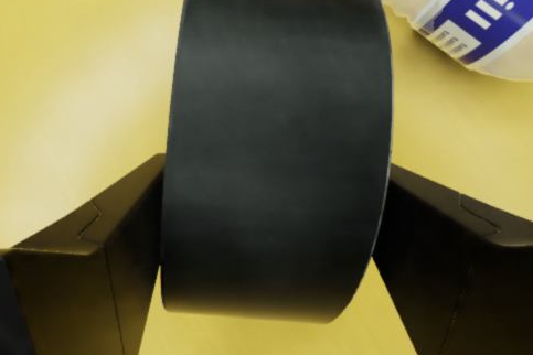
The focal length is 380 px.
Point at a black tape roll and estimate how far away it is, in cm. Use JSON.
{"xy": [316, 157], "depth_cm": 8.1}
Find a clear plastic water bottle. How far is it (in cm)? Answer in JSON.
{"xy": [530, 2], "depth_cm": 16.6}
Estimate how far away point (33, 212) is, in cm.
21.3
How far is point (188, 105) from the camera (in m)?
0.08
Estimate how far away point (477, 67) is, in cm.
19.5
